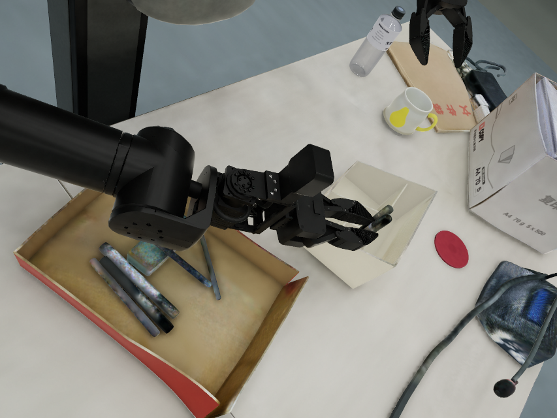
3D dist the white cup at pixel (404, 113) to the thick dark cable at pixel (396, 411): 26.3 inches
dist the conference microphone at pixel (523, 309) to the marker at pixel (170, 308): 27.6 inches
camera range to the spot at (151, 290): 22.7 inches
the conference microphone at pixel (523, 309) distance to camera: 32.0 inches
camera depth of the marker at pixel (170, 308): 22.6 inches
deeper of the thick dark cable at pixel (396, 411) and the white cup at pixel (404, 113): The white cup
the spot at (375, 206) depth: 34.0 inches
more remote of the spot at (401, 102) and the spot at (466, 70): The spot at (466, 70)
